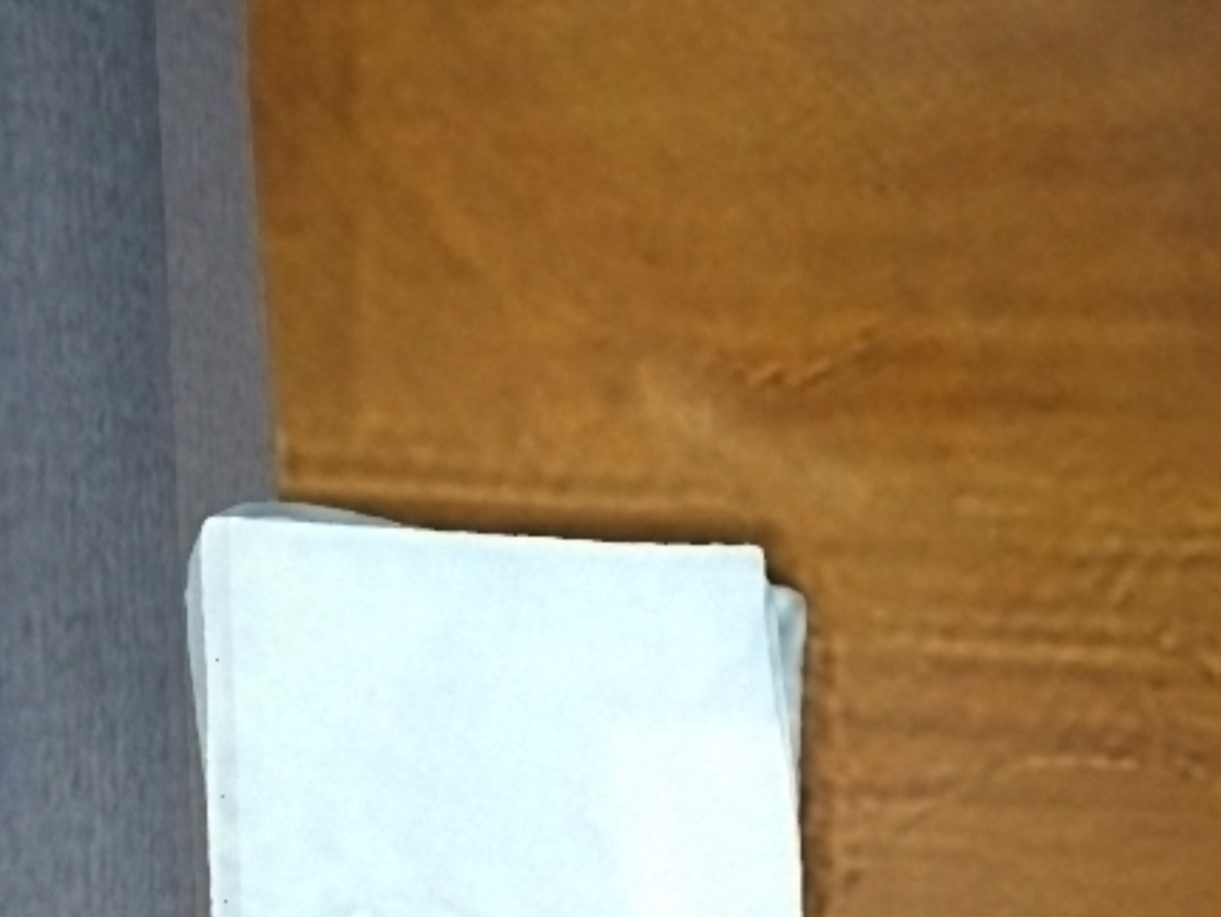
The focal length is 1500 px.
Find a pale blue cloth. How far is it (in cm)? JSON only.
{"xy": [430, 830], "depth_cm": 27.2}
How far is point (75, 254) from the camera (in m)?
0.354
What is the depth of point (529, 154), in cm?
25.9
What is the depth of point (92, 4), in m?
0.356
